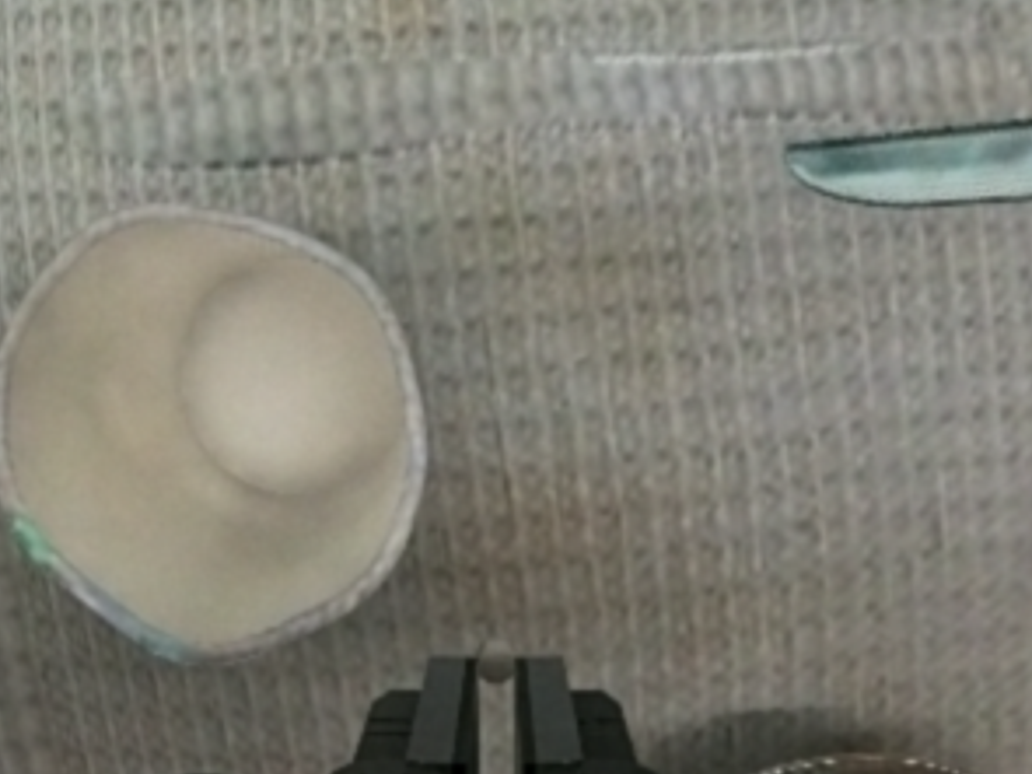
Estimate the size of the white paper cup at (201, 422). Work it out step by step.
Physical size ≈ 7.5 cm
Endpoints: (21, 302), (402, 556)
Size in pixels = √((402 - 21)² + (556 - 302)²) = 458 px
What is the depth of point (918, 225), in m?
0.261
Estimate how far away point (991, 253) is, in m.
0.262
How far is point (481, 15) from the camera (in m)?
0.254
